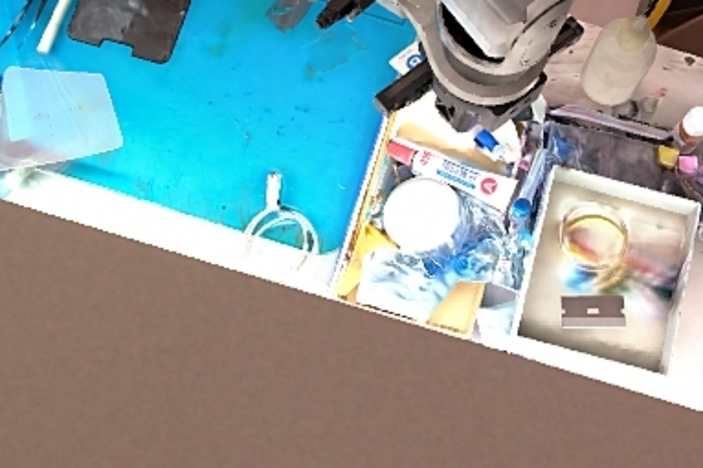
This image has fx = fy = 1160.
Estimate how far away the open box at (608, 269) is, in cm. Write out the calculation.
True span ≈ 11.8 cm
Edge pixels: (584, 370), (630, 183)
Span in the image = sqrt((630 - 584)^2 + (370 - 183)^2) = 193 px
Distance = focal length * true span / span in the image = 1160 * 11.8 / 193 = 70.9 cm
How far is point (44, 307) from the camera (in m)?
0.423
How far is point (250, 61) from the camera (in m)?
0.768
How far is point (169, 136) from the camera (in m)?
0.748
